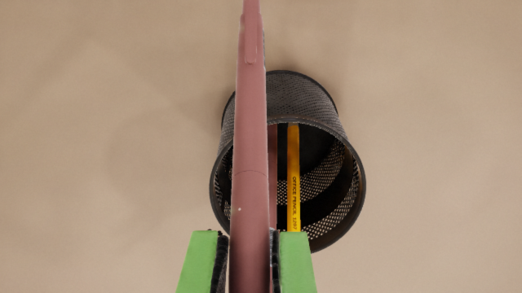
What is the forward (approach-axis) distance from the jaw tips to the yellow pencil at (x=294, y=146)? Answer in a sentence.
The remaining forward travel before the fingers are even with the yellow pencil at (x=294, y=146) is 0.179 m.

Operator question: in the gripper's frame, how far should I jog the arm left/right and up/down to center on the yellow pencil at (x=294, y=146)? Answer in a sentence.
The sideways and vertical offset from the gripper's axis to the yellow pencil at (x=294, y=146) is 0.023 m to the right and 0.029 m down.

